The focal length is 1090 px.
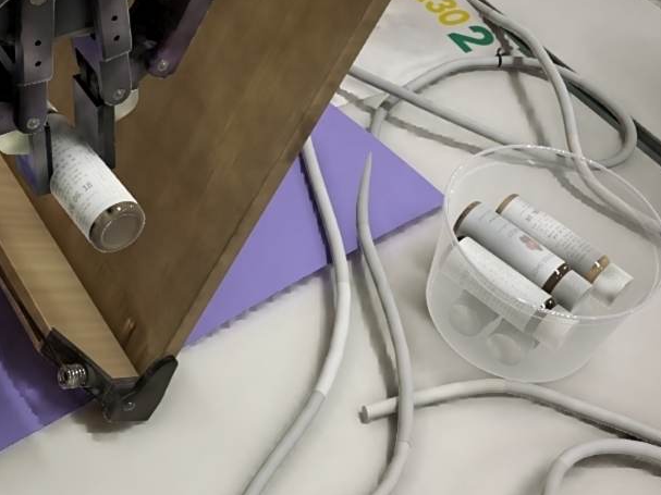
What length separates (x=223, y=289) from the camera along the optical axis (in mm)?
575

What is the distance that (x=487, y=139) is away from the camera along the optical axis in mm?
714

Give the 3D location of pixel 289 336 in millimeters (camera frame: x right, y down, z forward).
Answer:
(-22, 47, 571)

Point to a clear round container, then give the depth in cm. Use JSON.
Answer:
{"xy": [460, 289], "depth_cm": 55.5}

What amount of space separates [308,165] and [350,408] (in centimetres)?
15.9

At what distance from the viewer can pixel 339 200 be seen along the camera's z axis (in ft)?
2.082

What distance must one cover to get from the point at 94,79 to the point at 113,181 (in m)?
0.039

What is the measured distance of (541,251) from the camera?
0.581 m

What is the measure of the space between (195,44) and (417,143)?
258 mm

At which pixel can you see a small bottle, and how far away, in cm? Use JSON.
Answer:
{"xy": [107, 203], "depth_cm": 40.3}

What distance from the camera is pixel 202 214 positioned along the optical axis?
469mm

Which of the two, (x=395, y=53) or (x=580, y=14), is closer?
(x=395, y=53)

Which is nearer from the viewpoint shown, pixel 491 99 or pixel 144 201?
pixel 144 201

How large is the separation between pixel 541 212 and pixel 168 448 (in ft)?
0.793

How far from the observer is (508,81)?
0.762 meters

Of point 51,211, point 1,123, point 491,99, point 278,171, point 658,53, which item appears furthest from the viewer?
point 658,53

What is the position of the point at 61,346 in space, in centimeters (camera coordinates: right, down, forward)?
(-12.4, 4.6, 49.3)

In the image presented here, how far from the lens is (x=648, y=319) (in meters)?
0.632

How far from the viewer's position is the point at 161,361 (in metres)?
0.492
